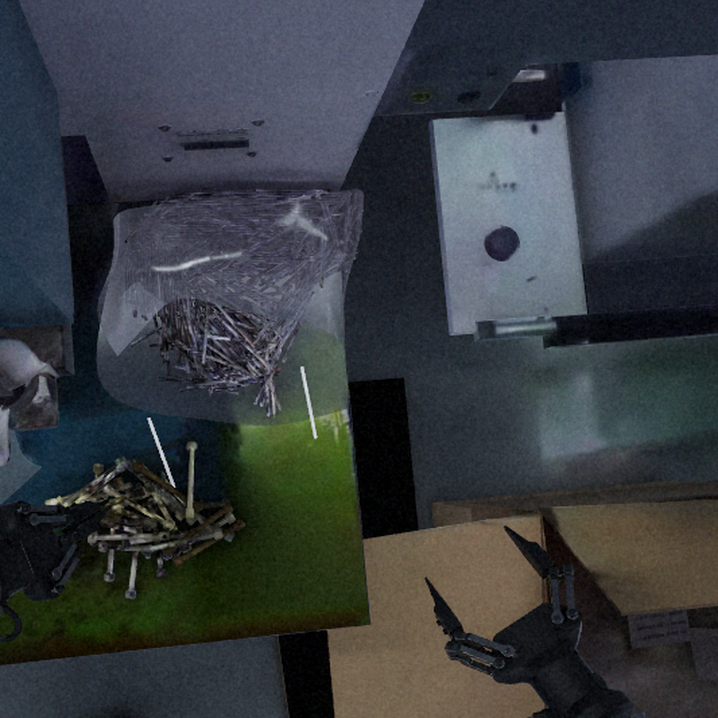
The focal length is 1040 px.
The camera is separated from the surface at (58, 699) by 1.58 meters.
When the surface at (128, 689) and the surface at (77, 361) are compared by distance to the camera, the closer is the surface at (77, 361).
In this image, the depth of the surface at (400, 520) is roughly 1.94 meters.
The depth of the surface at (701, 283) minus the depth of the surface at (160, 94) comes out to 1.00 meters.
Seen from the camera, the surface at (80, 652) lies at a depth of 1.05 meters.
